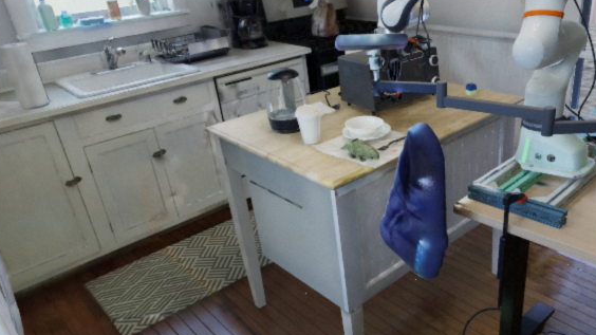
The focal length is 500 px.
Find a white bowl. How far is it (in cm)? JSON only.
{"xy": [359, 124], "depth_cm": 179.8}
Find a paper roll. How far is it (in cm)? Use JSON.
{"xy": [24, 70], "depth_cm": 224.6}
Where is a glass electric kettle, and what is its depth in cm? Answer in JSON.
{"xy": [282, 116], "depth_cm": 179.0}
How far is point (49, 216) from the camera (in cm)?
247.3
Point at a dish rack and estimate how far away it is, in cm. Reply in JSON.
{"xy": [197, 49], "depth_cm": 295.3}
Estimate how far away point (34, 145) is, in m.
2.339
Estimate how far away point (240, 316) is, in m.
2.306
